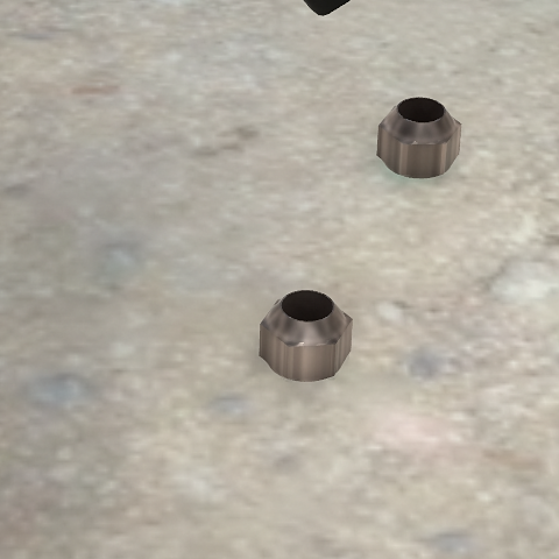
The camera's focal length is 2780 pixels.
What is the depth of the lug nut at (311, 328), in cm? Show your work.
True size ≈ 2.2 cm
Opposite edges: (279, 374), (333, 300)
Size in pixels = √((333 − 279)² + (374 − 300)²) = 92 px
Distance = focal length × true size ÷ size in pixels = 2780 × 2.2 ÷ 92 = 66.5 cm
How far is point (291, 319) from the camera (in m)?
0.65
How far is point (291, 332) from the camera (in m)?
0.65
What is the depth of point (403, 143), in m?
0.72
